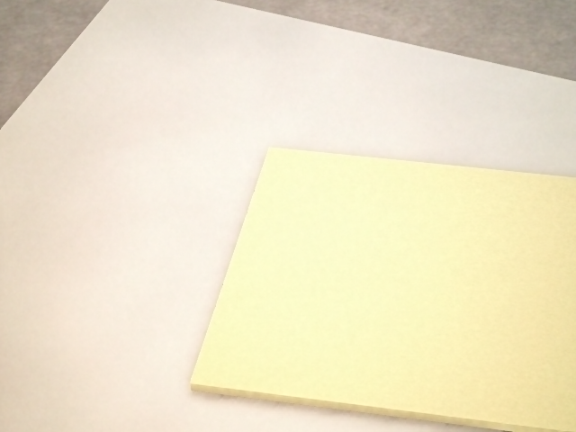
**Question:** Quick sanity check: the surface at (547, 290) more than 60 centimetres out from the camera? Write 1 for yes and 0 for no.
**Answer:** 1

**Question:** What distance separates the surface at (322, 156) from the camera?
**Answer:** Its depth is about 116.6 centimetres.

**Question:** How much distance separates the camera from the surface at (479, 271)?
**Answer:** Roughly 108.1 centimetres from the viewpoint.

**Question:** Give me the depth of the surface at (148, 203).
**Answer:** Depth: 115.4 centimetres.

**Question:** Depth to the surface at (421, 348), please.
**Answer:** Close to 103.8 centimetres.

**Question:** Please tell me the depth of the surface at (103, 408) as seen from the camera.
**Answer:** 102.8 centimetres or so.

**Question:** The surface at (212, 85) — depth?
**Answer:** The surface at (212, 85) sits about 123.9 centimetres away.

